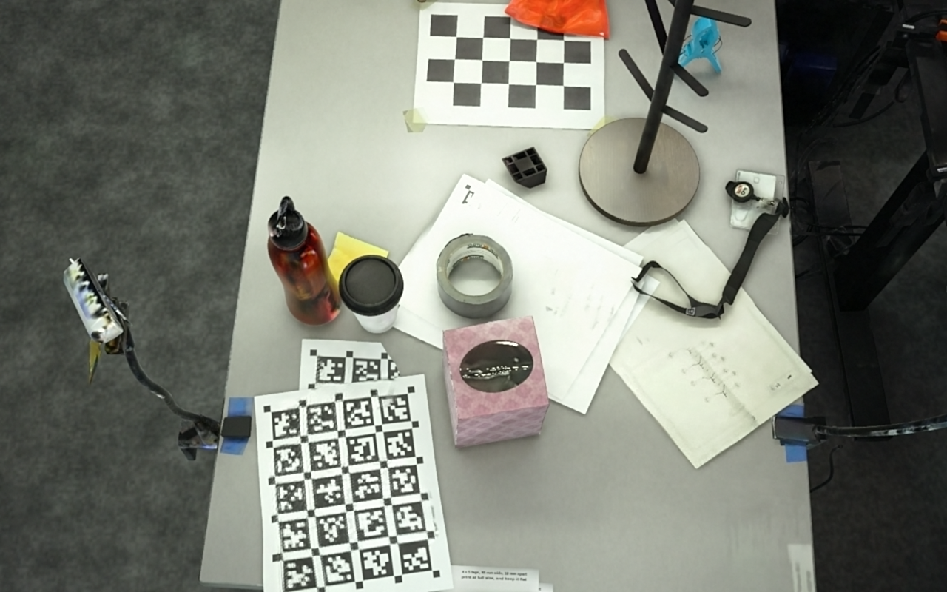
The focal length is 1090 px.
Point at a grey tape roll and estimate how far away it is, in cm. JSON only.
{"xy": [498, 254], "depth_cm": 144.3}
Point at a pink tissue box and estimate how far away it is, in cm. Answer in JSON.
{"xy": [486, 397], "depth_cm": 128.7}
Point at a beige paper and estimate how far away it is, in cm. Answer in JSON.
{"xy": [749, 385], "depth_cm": 142.6}
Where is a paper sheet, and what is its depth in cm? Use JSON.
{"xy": [587, 382], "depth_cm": 142.5}
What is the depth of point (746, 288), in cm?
148.4
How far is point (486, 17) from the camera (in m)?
1.655
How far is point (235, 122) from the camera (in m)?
2.448
